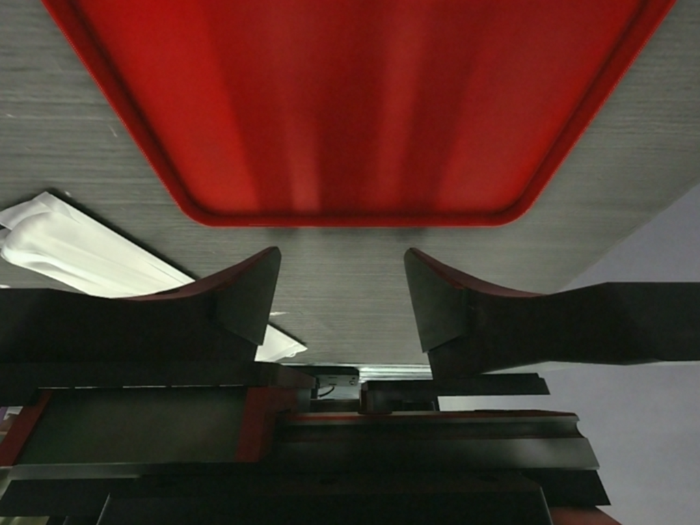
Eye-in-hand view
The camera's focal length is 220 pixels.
| depth to pixel (x=310, y=98) (mm) | 98 |
| pixel (x=224, y=485) depth (from camera) (mm) | 27 |
| pixel (x=681, y=65) distance from lens (mm) | 91 |
| which farther pixel (x=618, y=495) vs pixel (x=343, y=40) | pixel (x=618, y=495) |
